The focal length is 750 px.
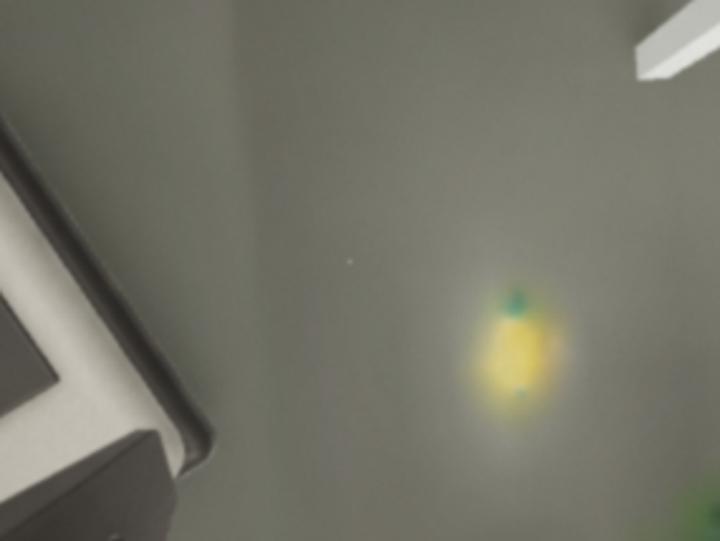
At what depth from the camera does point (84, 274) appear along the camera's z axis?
832 mm

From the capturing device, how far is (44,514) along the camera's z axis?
88 mm

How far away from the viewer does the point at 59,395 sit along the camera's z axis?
74.3 cm

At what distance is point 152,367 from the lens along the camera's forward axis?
0.834m

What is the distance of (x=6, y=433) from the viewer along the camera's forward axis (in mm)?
746

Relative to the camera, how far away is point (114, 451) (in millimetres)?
104

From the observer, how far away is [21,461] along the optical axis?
74.6cm

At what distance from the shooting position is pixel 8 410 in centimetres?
74.0
